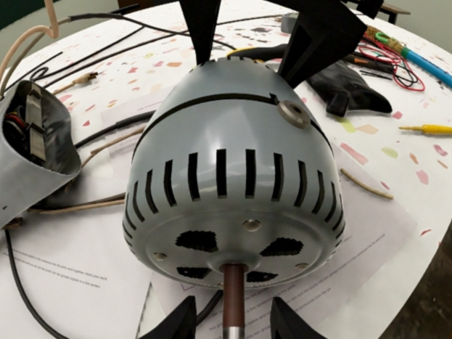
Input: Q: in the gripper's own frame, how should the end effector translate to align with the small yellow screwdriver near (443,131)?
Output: Right by 26.9 cm, up by 8.5 cm
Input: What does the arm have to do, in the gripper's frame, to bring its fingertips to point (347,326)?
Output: Right by 6.9 cm, down by 3.4 cm, forward by 1.1 cm
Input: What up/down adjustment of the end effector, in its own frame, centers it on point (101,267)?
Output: Down by 1.5 cm
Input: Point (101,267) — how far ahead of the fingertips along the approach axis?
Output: 4.2 cm
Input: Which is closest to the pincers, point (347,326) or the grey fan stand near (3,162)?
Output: Point (347,326)
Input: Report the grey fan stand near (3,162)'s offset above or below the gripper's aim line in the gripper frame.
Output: Up by 6.1 cm
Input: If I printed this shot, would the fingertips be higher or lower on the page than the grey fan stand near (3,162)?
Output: Lower
